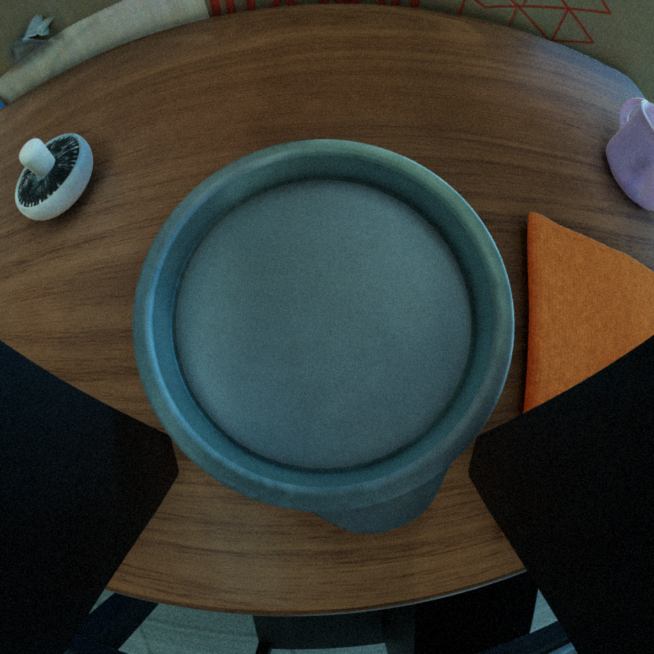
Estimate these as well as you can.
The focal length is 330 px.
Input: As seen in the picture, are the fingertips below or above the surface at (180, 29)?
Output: below
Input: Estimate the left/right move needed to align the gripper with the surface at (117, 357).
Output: 7 centimetres left
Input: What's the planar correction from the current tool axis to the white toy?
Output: 12 centimetres left, then 8 centimetres up
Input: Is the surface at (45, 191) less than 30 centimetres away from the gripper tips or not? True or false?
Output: true
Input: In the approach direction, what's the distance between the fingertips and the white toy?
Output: approximately 4 centimetres
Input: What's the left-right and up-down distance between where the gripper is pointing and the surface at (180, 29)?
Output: 10 centimetres left, then 22 centimetres up
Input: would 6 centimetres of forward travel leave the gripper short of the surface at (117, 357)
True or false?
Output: false
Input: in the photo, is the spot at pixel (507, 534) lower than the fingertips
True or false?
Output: true
